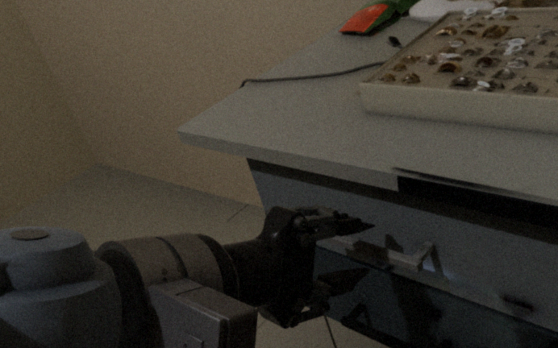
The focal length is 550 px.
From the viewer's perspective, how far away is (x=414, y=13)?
739mm

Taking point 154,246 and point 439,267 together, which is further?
point 439,267

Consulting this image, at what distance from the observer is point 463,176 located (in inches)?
16.22

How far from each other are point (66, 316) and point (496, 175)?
0.986 ft

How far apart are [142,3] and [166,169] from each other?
2.340 feet

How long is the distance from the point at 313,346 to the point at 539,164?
989mm

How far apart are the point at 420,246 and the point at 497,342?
11.0 cm

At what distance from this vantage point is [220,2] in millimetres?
1453

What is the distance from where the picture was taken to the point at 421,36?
1.960 ft

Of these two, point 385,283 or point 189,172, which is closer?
point 385,283

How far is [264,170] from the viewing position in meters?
0.62

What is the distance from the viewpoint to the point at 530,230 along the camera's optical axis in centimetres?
40.9

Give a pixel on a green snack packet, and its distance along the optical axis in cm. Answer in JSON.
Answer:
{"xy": [365, 19], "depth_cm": 76.2}

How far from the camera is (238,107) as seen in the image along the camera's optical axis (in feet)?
2.16

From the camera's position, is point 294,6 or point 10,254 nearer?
point 10,254

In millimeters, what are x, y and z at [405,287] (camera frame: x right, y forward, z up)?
(126, 553, -114)

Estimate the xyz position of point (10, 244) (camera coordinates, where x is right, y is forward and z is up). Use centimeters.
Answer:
(-13.4, 27.6, -3.5)

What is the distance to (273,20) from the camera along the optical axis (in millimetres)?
1364
